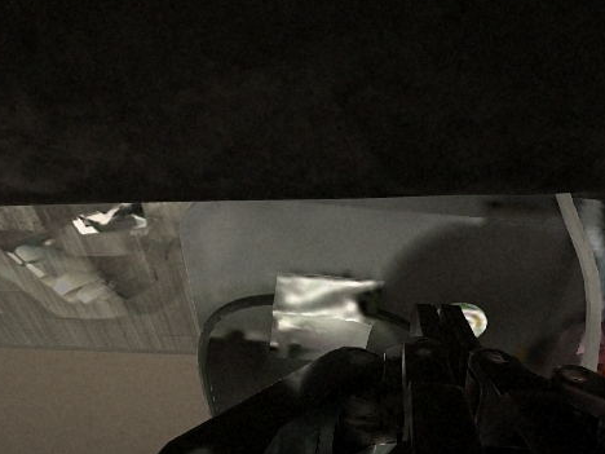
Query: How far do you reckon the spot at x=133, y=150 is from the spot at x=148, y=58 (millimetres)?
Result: 20
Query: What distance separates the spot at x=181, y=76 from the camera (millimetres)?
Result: 86
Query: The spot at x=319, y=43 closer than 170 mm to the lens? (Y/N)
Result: Y
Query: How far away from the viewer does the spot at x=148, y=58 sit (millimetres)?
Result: 85
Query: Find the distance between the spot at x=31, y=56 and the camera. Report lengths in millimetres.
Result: 87
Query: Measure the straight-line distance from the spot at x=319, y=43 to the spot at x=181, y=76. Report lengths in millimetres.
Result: 27
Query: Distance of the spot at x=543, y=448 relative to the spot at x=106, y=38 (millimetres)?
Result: 108
